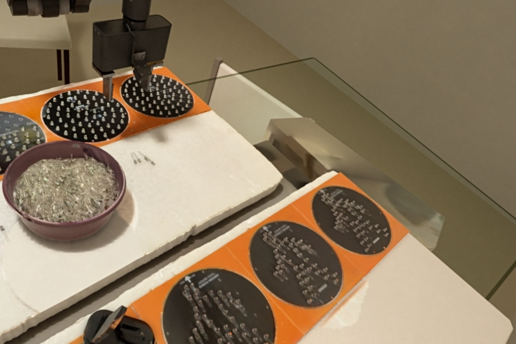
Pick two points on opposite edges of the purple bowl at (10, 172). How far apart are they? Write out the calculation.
True size ≈ 19.0 cm
Opposite edges: (24, 222), (105, 151)
Size in the image = √((105 − 24)² + (222 − 151)²) = 108 px
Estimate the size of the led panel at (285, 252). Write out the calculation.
True size ≈ 20.6 cm
Opposite edges: (258, 223), (334, 305)
Size in the image = √((334 − 258)² + (305 − 223)²) = 112 px
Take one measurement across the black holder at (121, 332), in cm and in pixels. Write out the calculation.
True size ≈ 10.2 cm
Opposite edges: (86, 323), (154, 341)
Size in the image = √((154 − 86)² + (341 − 323)²) = 70 px
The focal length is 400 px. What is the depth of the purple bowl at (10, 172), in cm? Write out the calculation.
Depth = focal length × true size / size in the image = 400 × 19.0 / 108 = 70.4 cm
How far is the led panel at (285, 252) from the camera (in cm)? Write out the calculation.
Depth = focal length × true size / size in the image = 400 × 20.6 / 112 = 73.6 cm
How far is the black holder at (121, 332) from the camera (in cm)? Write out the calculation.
Depth = focal length × true size / size in the image = 400 × 10.2 / 70 = 58.3 cm
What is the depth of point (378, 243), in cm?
85.9
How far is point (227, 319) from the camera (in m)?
0.653
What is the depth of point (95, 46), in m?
0.706
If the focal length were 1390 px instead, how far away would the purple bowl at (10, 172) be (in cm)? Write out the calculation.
Depth = focal length × true size / size in the image = 1390 × 19.0 / 108 = 244.5 cm
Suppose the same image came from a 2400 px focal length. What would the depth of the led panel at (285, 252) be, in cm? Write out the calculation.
Depth = focal length × true size / size in the image = 2400 × 20.6 / 112 = 441.4 cm
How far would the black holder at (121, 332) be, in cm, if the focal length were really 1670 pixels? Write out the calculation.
Depth = focal length × true size / size in the image = 1670 × 10.2 / 70 = 243.3 cm
